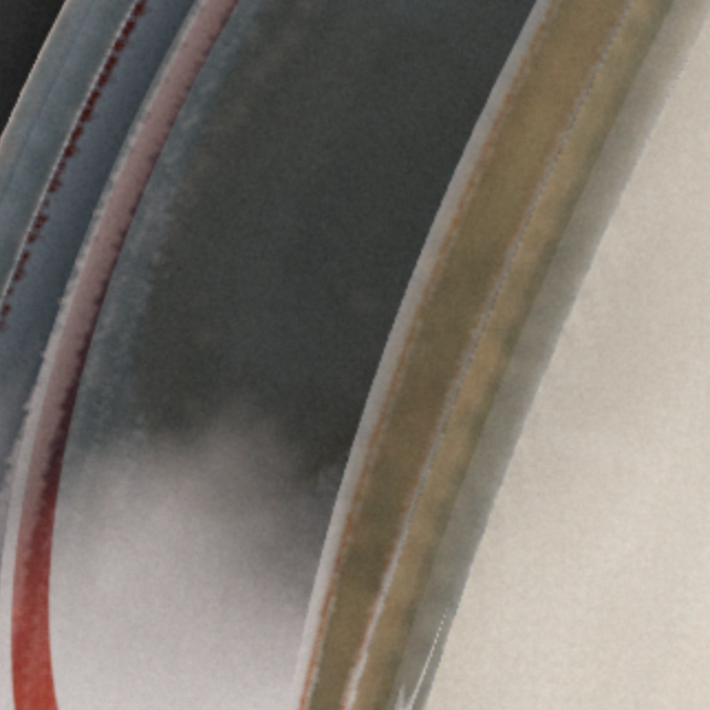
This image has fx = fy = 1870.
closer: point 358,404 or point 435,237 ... Point 435,237.
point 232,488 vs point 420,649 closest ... Point 420,649.
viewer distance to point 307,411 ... 15.4 centimetres.
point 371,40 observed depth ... 13.7 centimetres.
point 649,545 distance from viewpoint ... 14.0 centimetres.
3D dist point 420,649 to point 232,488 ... 7.7 centimetres.
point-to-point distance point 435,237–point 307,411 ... 7.1 centimetres.
